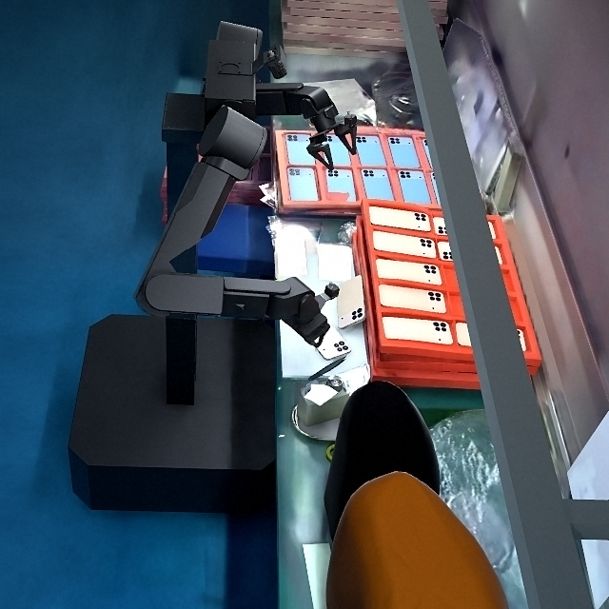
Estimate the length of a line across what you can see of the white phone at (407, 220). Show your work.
Physical span ≈ 16.5 cm
Opposite edges: (370, 215), (429, 223)
Span in the image = √((429 - 370)² + (223 - 215)²) = 60 px
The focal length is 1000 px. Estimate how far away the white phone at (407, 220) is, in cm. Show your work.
Distance from the camera = focal length · physical span / span in the image = 1000 · 16.5 / 60 = 275.0 cm
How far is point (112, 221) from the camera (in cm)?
392.6
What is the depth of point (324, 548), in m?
2.062
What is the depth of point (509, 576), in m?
2.047
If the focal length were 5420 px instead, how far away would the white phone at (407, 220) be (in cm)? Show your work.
Distance from the camera = focal length · physical span / span in the image = 5420 · 16.5 / 60 = 1490.5 cm
